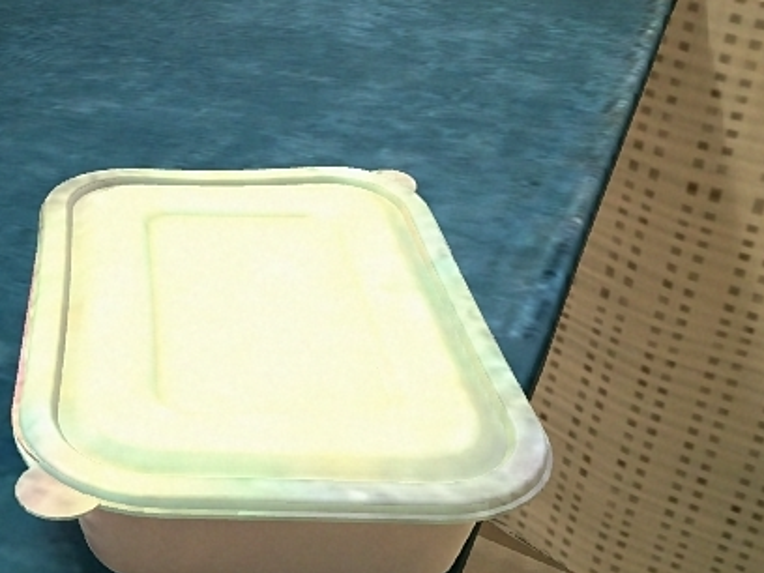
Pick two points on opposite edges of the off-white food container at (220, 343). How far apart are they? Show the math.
Real size ~ 13.8 cm
Opposite edges: (26, 341), (498, 346)
Apparent size = sqrt((498 - 26)**2 + (346 - 341)**2) = 472 px
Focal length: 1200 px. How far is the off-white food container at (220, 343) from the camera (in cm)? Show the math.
Depth = focal length * real size / apparent size = 1200 * 13.8 / 472 = 35.1 cm
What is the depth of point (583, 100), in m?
0.676
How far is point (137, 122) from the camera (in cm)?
61.2
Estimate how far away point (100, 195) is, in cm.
42.0
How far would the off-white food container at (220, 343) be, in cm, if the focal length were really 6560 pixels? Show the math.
Depth = focal length * real size / apparent size = 6560 * 13.8 / 472 = 191.8 cm
